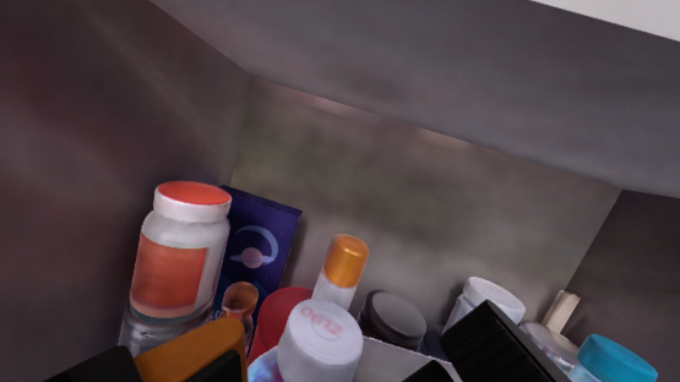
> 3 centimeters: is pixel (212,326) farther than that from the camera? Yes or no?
Yes
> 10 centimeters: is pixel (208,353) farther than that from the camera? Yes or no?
No
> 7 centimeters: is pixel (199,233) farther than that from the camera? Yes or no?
Yes
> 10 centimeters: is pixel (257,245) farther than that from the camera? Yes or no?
Yes
